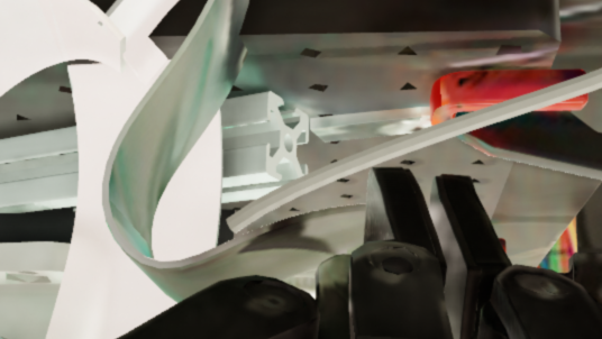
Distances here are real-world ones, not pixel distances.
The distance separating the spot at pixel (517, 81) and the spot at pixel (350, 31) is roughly 49 millimeters.
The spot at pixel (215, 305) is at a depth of 115 millimeters.
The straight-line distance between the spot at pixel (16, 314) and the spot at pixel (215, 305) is 229 millimeters.
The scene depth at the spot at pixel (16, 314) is 323 millimeters.
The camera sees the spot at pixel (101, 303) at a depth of 250 millimeters.
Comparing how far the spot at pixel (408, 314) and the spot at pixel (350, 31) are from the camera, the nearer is the spot at pixel (408, 314).
